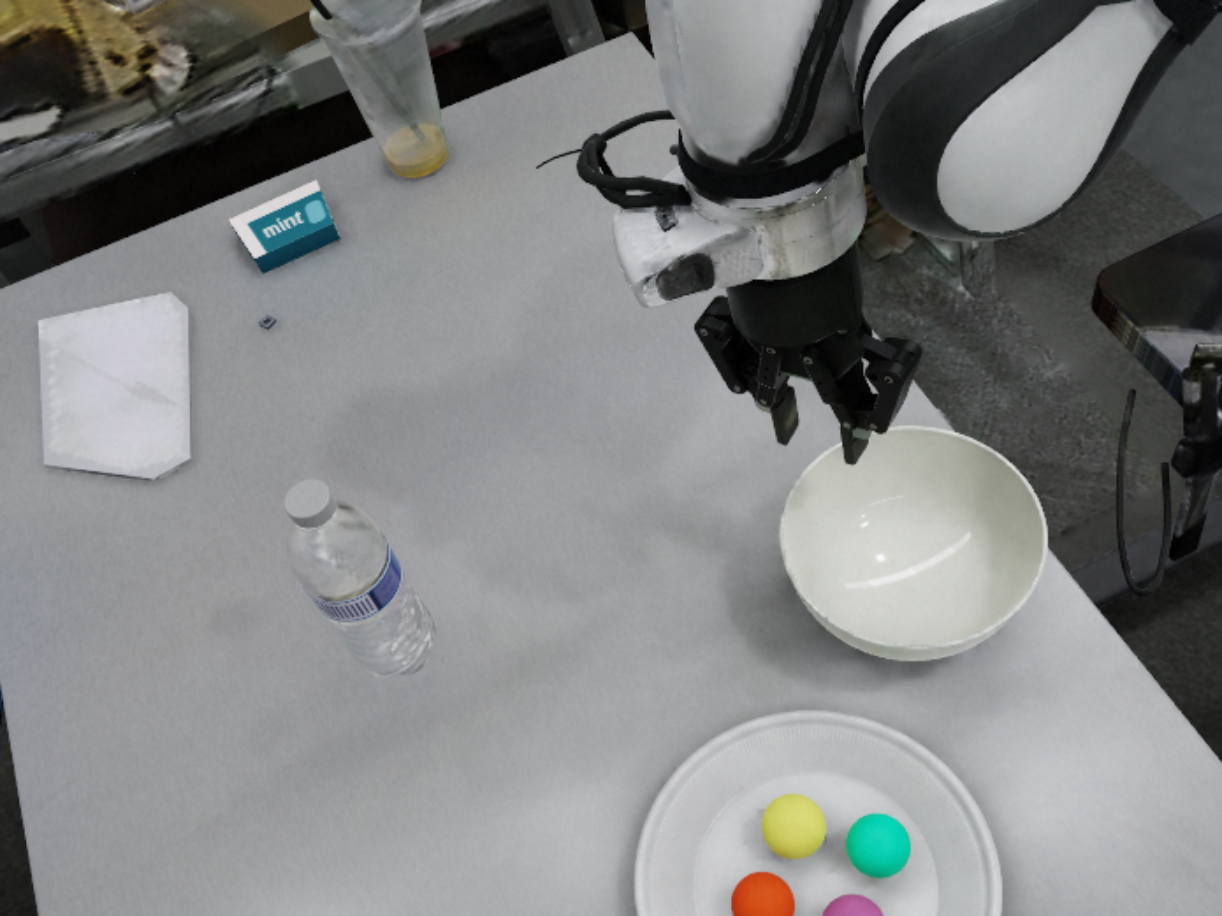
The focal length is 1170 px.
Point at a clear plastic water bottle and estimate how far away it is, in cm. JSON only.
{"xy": [370, 582], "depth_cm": 75.4}
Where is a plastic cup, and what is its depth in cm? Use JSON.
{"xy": [403, 120], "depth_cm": 109.0}
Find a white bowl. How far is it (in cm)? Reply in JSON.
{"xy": [946, 500], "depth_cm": 84.7}
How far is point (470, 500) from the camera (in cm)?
94.1
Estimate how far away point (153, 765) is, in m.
0.855
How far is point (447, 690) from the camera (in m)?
0.854
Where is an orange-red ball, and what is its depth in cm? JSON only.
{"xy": [753, 915], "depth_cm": 70.2}
